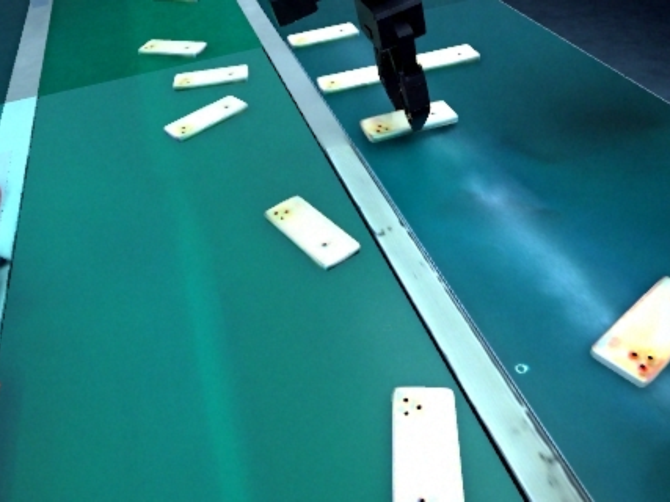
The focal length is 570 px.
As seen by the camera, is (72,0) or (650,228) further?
(72,0)

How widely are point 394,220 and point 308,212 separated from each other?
0.098m

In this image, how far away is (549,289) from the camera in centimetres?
54.2

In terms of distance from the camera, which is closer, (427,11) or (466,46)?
(466,46)

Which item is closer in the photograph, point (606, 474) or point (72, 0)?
point (606, 474)

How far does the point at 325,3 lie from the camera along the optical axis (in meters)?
1.144

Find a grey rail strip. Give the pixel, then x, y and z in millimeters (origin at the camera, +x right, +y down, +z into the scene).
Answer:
(487, 399), at (122, 119, 462)

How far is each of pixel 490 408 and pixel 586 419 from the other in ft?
0.233

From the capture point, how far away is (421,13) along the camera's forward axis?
0.628m

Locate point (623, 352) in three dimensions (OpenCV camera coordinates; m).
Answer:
(0.237, 0.083, 0.474)

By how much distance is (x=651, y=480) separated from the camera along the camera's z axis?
0.404m

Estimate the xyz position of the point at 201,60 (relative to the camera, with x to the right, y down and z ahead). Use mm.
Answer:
(-234, -335, 1003)

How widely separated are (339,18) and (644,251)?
740 mm

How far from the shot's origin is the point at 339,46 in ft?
3.244

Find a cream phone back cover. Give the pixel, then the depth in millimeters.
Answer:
(394, 123), 751 millimeters

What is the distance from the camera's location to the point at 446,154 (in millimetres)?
720

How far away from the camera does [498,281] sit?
21.85 inches

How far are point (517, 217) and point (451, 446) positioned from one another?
287 millimetres

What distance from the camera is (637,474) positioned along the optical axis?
1.340 ft
